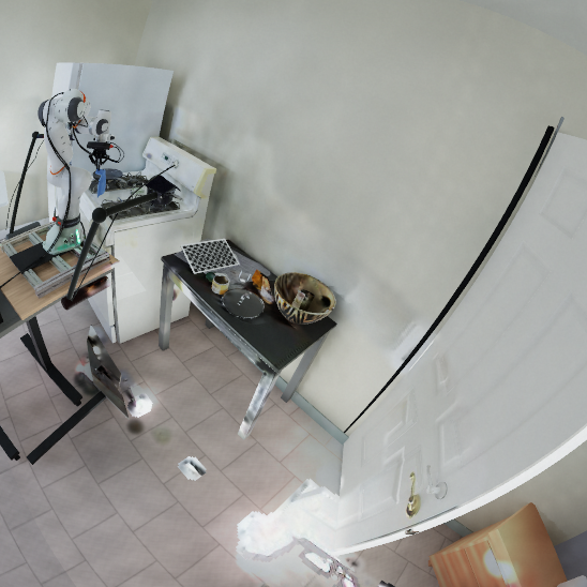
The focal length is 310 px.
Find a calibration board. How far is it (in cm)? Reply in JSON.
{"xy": [209, 261], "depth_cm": 163.1}
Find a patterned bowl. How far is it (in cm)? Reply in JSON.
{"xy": [327, 300], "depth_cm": 153.3}
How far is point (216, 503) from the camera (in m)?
1.300
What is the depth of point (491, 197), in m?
0.971
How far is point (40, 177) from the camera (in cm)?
214.9
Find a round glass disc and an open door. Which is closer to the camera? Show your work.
Round glass disc: at (246, 303), depth: about 145.8 cm
Open door: at (443, 333), depth: about 121.8 cm
Comparison: 121.8 < 145.8
Closer to the camera: open door
